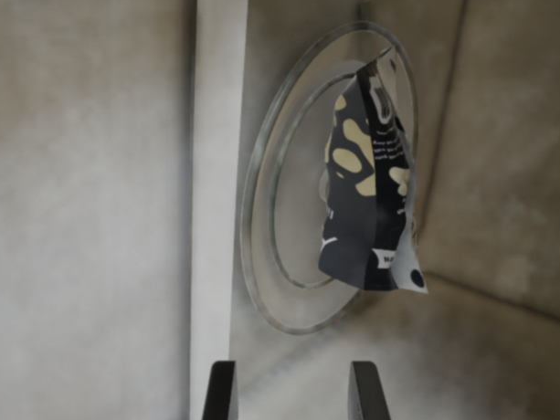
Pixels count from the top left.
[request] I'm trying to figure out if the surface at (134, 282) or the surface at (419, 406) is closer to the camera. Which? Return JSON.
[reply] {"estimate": "surface at (134, 282)"}
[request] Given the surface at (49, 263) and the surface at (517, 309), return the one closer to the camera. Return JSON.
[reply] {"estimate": "surface at (49, 263)"}
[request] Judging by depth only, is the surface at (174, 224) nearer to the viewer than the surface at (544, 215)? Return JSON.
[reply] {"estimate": true}
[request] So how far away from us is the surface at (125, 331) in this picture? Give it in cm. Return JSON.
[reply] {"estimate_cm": 28.6}
